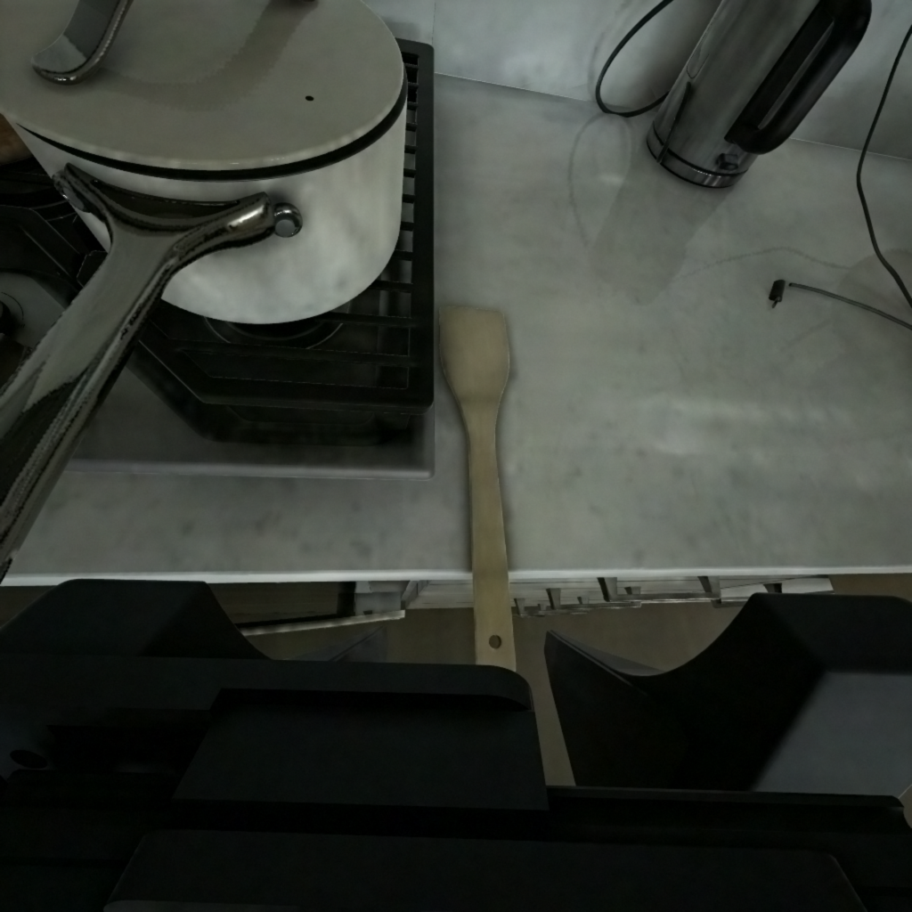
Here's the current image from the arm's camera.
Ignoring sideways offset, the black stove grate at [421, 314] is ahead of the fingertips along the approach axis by 21.2 cm.
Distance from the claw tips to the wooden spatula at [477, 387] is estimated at 22.0 cm.
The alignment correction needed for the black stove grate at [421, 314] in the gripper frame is 3.5 cm to the left and 8.8 cm up.
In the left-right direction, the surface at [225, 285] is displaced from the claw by 13.5 cm to the left.
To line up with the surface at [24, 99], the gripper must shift left.
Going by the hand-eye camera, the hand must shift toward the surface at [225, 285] up.
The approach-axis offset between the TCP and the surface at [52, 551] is 8.1 cm.
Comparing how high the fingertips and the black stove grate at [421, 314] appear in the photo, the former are lower.
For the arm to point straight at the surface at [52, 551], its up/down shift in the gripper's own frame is 3.2 cm down.
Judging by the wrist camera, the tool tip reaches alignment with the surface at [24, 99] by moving up.
